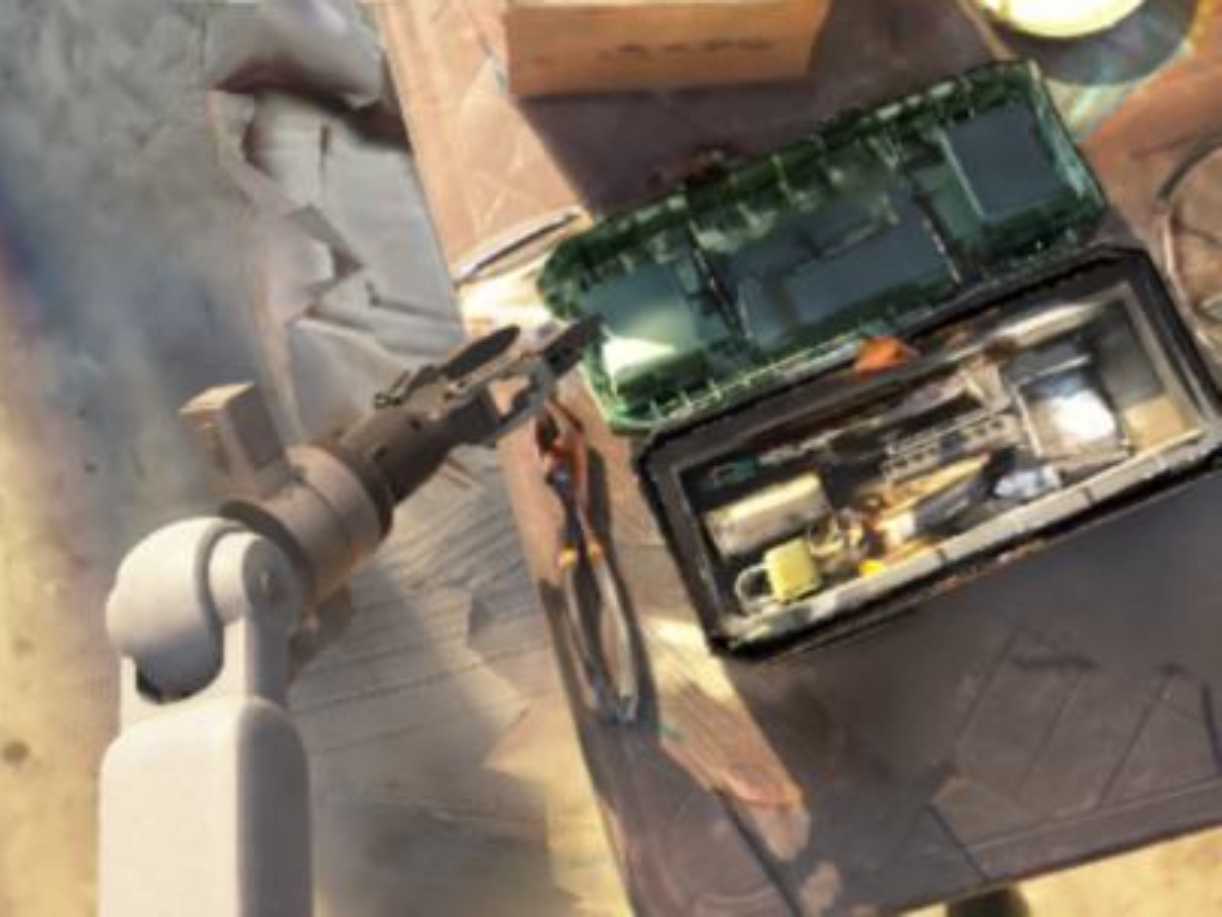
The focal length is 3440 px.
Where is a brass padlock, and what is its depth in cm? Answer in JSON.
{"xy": [793, 561], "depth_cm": 195.0}
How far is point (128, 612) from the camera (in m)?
1.817
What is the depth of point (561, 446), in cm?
204.6
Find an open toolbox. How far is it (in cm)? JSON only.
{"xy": [975, 210], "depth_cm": 199.4}
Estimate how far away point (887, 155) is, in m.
2.061
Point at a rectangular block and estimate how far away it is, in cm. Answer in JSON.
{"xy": [812, 500], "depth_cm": 196.1}
